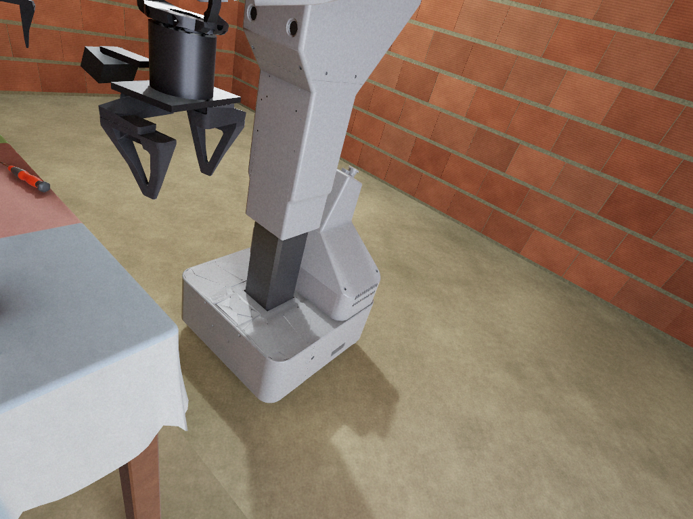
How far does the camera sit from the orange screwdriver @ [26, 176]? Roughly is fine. 0.6 m
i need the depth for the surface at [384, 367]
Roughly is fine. 1.4 m
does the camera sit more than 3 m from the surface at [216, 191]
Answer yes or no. no
